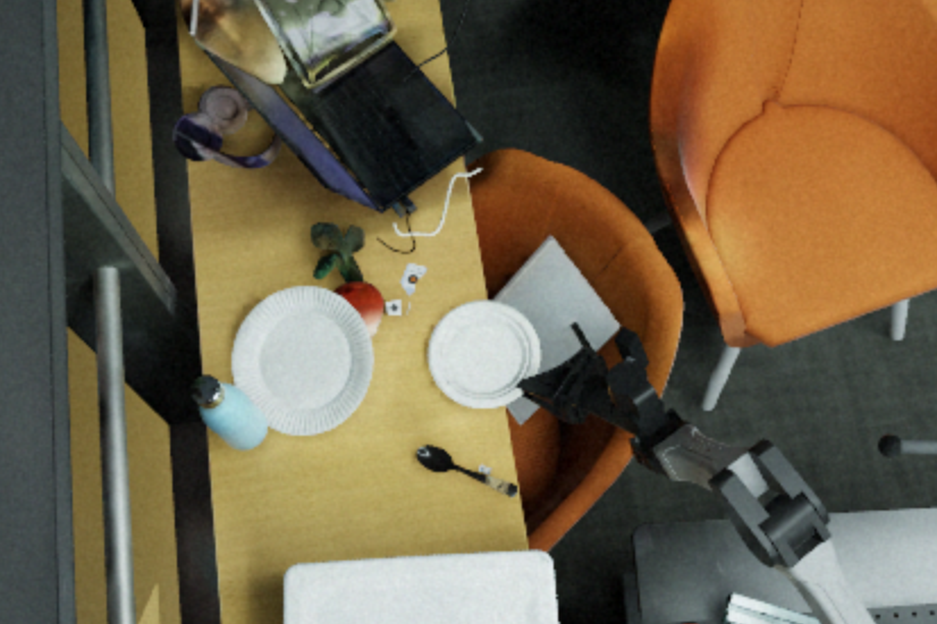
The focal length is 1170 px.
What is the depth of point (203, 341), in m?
1.84
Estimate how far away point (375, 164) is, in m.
1.92
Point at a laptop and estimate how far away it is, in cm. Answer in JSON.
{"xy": [384, 132], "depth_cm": 193.9}
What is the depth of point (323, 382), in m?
1.79
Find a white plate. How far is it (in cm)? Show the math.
Position in the image: (491, 357)
Edge pixels: (428, 353), (539, 353)
Apparent size = 539 - 428 = 111 px
Physical size ≈ 17.1 cm
Distance = focal length · physical size / apparent size = 1170 · 17.1 / 111 = 180.2 cm
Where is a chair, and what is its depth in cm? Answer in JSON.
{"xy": [831, 87], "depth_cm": 224.5}
